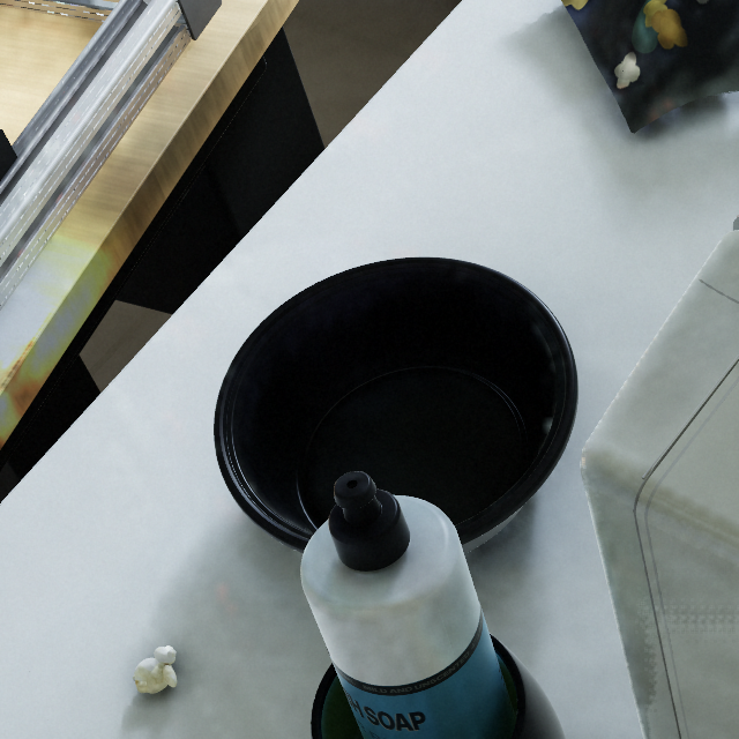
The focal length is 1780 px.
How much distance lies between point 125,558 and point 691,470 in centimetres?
47.1

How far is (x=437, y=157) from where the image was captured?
1042mm

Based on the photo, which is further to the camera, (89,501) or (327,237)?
(327,237)

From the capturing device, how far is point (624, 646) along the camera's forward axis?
596 mm

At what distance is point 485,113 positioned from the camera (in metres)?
1.055

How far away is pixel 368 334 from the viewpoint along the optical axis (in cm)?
94.0

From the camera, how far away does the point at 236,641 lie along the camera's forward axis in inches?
34.25

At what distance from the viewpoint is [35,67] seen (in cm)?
117.3

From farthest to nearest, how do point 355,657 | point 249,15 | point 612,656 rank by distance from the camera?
point 249,15 → point 612,656 → point 355,657

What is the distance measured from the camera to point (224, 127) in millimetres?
1180

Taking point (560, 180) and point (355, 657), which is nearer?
point (355, 657)

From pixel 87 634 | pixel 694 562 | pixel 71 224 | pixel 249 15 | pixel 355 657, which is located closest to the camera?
pixel 694 562

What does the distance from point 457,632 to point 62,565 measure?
32.6 cm

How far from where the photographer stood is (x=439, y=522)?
2.162ft

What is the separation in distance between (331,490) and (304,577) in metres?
0.249

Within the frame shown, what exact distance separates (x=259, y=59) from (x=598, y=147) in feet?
0.872

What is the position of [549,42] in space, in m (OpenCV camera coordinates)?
(0.109, -0.199, 1.080)

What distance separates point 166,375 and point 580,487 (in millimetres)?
248

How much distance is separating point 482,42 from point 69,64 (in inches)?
10.87

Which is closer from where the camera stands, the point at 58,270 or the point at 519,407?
the point at 519,407

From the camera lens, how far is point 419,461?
2.969ft

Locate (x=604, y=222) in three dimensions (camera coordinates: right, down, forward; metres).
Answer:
(0.130, -0.081, 0.982)

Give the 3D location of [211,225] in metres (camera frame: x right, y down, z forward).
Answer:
(-0.109, -0.100, 1.233)
